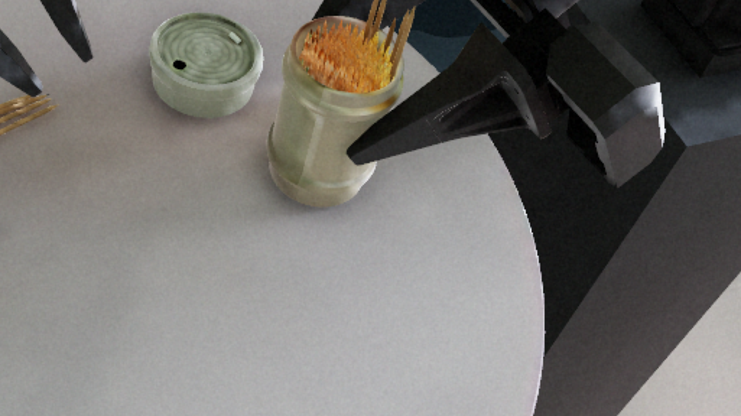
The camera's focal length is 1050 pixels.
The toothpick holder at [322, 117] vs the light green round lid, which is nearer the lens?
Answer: the toothpick holder
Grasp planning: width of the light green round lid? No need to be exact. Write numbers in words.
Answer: five centimetres
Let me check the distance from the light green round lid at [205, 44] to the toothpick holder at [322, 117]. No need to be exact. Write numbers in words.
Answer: nine centimetres
